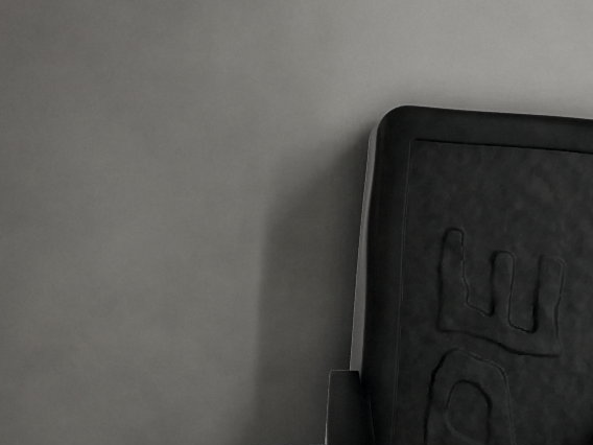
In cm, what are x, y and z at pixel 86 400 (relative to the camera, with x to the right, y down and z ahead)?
(-4.4, 3.7, 19.0)

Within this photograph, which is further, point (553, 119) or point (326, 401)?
point (326, 401)

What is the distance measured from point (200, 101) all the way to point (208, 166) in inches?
0.54

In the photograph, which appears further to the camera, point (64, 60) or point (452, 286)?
point (64, 60)

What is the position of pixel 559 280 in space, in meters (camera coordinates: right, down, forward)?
(0.047, 0.010, 0.155)

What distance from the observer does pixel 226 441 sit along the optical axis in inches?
7.38

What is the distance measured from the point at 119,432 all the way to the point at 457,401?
75 mm

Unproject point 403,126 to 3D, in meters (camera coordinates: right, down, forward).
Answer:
(0.019, -0.017, 0.156)

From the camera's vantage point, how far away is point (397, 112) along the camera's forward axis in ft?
0.51

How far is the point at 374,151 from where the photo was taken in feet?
0.53

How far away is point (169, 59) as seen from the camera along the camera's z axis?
0.627ft

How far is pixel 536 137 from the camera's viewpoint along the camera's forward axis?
6.10 inches

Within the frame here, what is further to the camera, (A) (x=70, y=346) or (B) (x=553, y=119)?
(A) (x=70, y=346)

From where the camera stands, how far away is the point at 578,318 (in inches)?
6.10

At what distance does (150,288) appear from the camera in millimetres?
190

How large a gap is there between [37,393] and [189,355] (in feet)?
0.11

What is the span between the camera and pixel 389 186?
0.511 ft

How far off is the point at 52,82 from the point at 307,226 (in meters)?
0.06

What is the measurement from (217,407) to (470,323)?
0.06m

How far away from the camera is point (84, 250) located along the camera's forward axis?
191 mm
